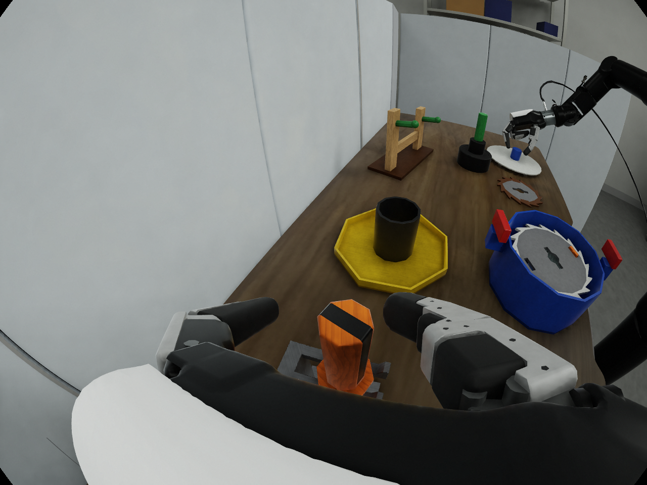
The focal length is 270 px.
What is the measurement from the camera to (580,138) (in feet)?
2.738

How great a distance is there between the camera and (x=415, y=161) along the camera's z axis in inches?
24.87

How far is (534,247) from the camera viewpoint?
323mm

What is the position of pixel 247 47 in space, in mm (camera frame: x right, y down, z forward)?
(-96, -245, 271)

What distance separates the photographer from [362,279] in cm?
37.0

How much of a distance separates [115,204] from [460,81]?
54.64 inches

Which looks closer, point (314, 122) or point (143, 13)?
point (143, 13)

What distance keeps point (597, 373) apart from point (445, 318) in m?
0.412

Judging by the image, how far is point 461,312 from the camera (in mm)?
87

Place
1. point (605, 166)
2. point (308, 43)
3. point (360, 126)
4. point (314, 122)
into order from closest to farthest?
point (308, 43) < point (314, 122) < point (360, 126) < point (605, 166)

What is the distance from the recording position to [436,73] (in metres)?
1.054

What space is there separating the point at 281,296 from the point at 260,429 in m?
0.355

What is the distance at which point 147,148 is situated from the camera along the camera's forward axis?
21.1 centimetres

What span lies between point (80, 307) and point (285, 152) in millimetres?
363

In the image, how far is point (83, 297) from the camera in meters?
0.179

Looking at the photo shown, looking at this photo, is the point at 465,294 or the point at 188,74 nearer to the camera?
the point at 188,74

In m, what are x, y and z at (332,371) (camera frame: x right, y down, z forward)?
(0.005, 0.069, 0.135)
